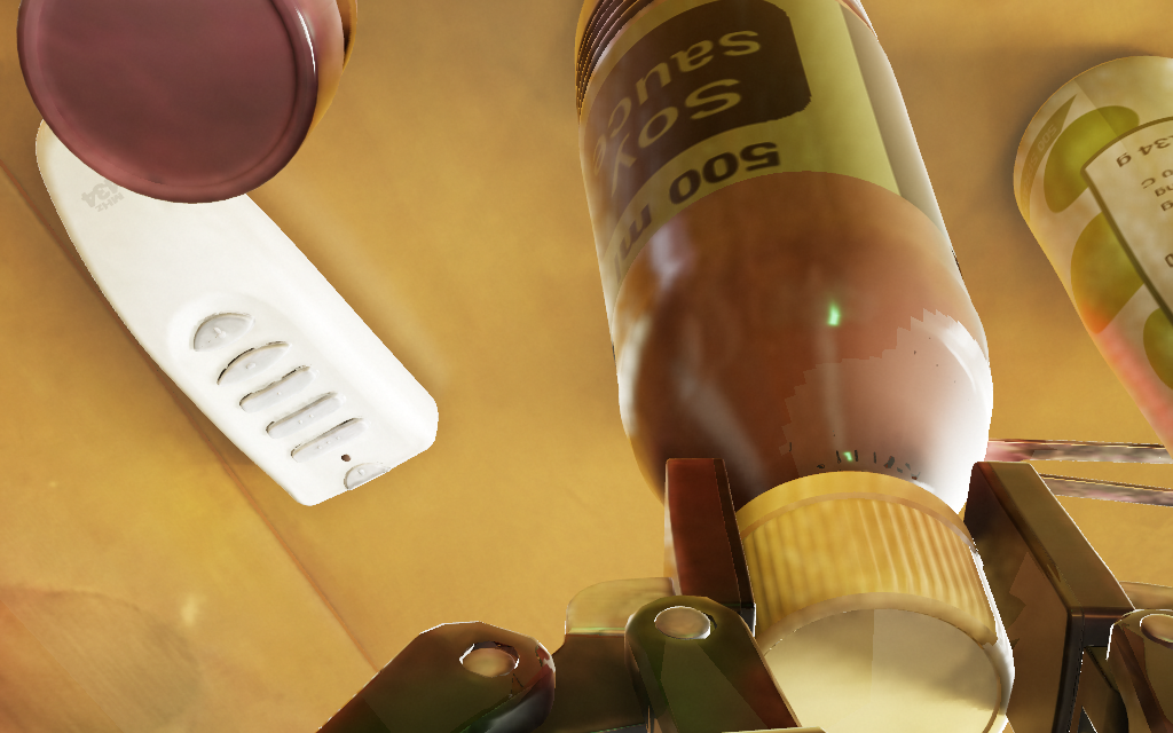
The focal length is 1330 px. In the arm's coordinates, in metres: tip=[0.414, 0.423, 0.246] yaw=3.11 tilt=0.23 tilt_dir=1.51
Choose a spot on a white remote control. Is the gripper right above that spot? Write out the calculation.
White remote control: at (206, 324)
Where the gripper would land: (724, 33)
Gap right in the picture ≈ -0.133 m
Gap up in the picture ≈ -0.073 m
Picture right, in the arm's axes = (cos(yaw), sin(yaw)) = (cos(3.11), sin(3.11)) = (-1.000, 0.032)
Picture up, in the arm's axes = (-sin(yaw), cos(yaw)) = (-0.032, -1.000)
Move = gap right × picture right + gap up × picture up = -0.133 × (-1.000, 0.032) + (-0.073) × (-0.032, -1.000) = (0.135, 0.069) m
Goal = tip + move = (0.414, 0.423) + (0.135, 0.069) = (0.549, 0.492) m
Length of the move = √(0.135² + 0.069²) = 0.152 m
Lined up (within 0.02 m)? 0.152 ≥ 0.02, so no
